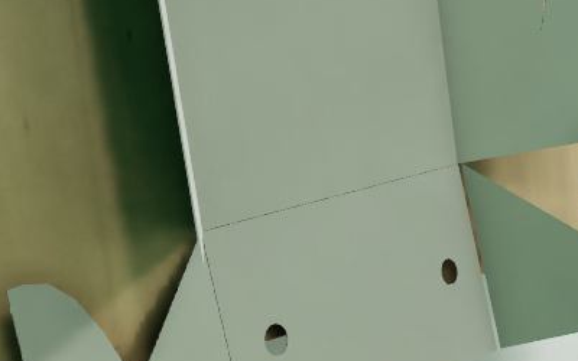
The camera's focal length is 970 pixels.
> Please report the distance between the lens and the pale grey cardboard box at (431, 3).
(A) 34cm
(B) 76cm
(C) 51cm
A
> Of the surface at (528, 88) and the surface at (288, 70), which lies nearer to the camera?
(A) the surface at (528, 88)
(B) the surface at (288, 70)
B
> Depth estimate for the surface at (146, 269), please.
(A) 25cm
(B) 14cm
A
> camera to the surface at (538, 338) distance pls
(A) 35cm
(B) 17cm
(C) 74cm
(D) 155cm
A
> Give me the depth of the surface at (348, 161).
(A) 8cm
(B) 16cm
(C) 31cm
C
> Okay, the surface at (570, 150) versus the surface at (351, 194): which one's closer to the camera?
(A) the surface at (570, 150)
(B) the surface at (351, 194)
B
> How far do you reckon the surface at (538, 338) is from the pale grey cardboard box at (431, 3)?
(A) 3cm
(B) 13cm
(C) 7cm
B
